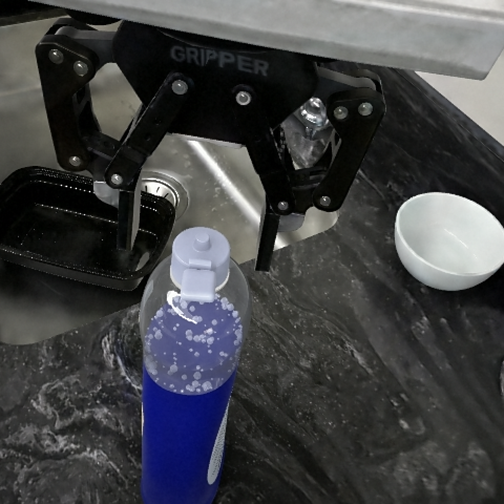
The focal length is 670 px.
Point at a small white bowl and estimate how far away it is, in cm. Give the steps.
Location: (465, 238)
Opposite edges: (408, 200), (486, 279)
Size in pixels = √((486 − 408)² + (279 − 200)²) = 111 px
Real size ≈ 11.7 cm
Depth = focal length × real size / size in pixels = 670 × 11.7 / 111 = 70.6 cm
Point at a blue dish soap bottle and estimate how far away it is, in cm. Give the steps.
Location: (206, 364)
Opposite edges: (142, 379), (234, 379)
Size in pixels = 234 − 142 = 92 px
Real size ≈ 5.3 cm
Depth = focal length × real size / size in pixels = 670 × 5.3 / 92 = 38.6 cm
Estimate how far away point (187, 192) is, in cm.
96.3
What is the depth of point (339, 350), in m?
0.635
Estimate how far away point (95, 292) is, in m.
0.818
